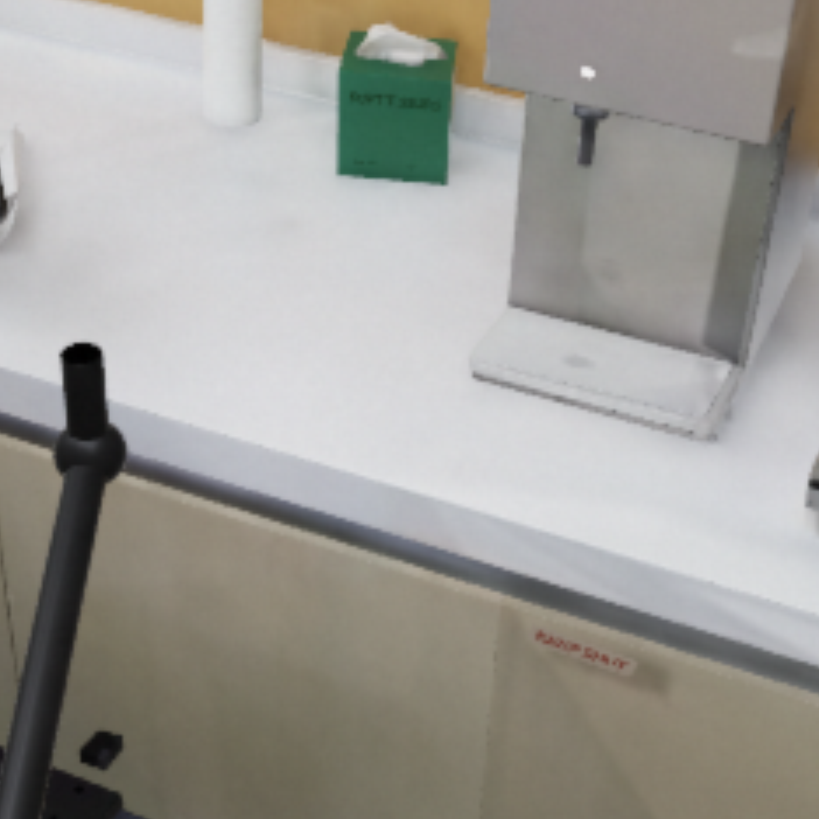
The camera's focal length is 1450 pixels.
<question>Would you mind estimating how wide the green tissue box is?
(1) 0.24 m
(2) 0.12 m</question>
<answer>(2) 0.12 m</answer>
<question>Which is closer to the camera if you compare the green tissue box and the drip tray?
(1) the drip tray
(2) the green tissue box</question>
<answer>(1) the drip tray</answer>
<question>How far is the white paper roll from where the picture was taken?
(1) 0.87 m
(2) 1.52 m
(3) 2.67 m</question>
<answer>(2) 1.52 m</answer>
